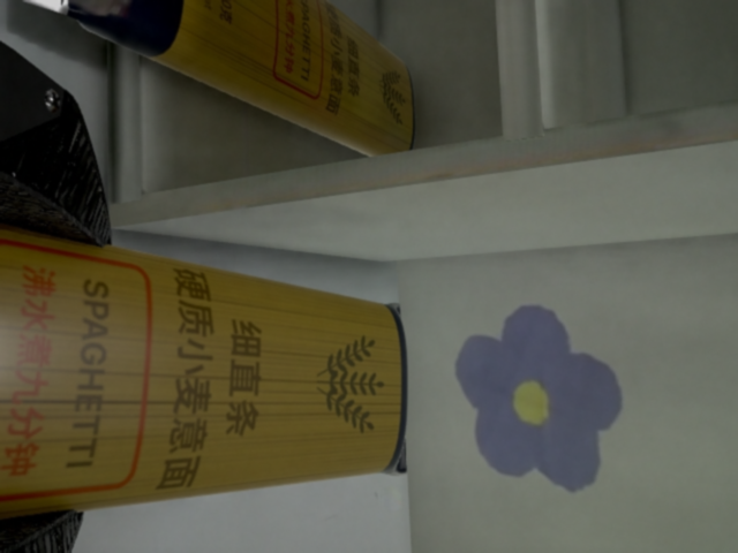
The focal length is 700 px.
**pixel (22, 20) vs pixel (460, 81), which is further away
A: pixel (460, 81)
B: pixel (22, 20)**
A

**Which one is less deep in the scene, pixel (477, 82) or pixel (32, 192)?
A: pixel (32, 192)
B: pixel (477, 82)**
A

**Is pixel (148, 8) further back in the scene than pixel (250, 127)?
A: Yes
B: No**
B

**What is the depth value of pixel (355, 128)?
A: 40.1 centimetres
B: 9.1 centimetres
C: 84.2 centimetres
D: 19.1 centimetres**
A

